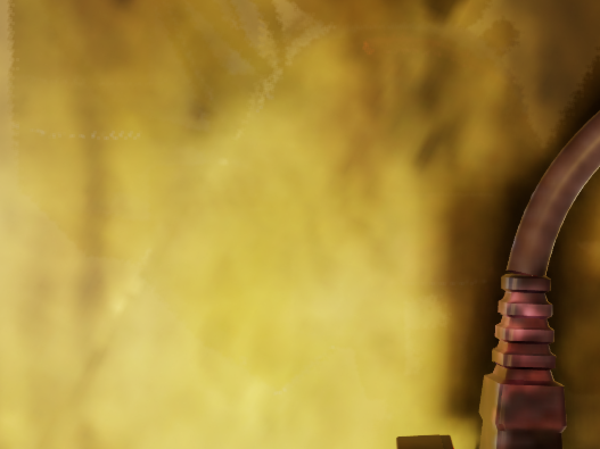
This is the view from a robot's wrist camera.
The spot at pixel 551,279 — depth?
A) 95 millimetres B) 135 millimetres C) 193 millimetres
C) 193 millimetres
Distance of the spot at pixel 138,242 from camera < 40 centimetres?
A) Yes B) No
A) Yes
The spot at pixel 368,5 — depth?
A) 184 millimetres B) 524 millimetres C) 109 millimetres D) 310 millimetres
A) 184 millimetres
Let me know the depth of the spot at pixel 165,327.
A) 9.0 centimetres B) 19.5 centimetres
B) 19.5 centimetres
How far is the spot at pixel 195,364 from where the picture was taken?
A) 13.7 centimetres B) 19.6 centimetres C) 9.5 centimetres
B) 19.6 centimetres
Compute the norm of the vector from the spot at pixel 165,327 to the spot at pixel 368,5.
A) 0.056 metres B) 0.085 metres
A) 0.056 metres
